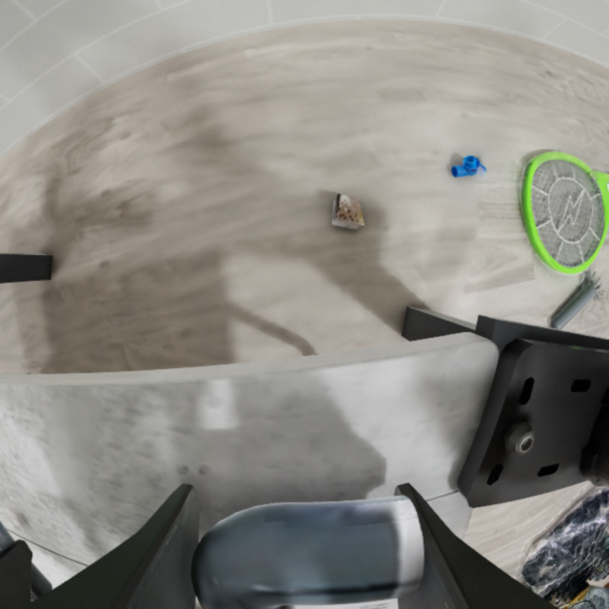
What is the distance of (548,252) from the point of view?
0.379m

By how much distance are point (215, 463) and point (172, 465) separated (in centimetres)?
1.8

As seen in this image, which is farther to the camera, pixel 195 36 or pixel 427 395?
pixel 195 36

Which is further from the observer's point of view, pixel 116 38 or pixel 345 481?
pixel 116 38

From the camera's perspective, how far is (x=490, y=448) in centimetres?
8.6

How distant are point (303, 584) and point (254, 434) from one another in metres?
0.051

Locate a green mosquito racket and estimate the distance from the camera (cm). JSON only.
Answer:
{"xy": [578, 231], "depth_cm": 38.3}

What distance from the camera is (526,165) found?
377mm

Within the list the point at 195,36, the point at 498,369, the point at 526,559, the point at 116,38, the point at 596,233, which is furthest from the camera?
the point at 526,559

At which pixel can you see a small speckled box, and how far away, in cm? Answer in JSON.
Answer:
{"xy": [347, 208], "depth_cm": 35.2}

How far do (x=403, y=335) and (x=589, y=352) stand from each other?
32.1 centimetres

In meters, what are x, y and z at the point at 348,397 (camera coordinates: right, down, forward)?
(0.014, 0.029, 0.093)

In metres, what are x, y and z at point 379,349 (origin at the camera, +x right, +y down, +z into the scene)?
(0.026, 0.016, 0.102)

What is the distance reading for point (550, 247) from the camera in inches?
15.17

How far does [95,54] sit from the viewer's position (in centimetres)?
27.3

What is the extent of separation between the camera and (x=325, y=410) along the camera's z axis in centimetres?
9.3

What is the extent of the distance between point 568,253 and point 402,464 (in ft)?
1.763

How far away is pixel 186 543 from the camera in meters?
0.069

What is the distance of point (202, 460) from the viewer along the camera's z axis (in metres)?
0.095
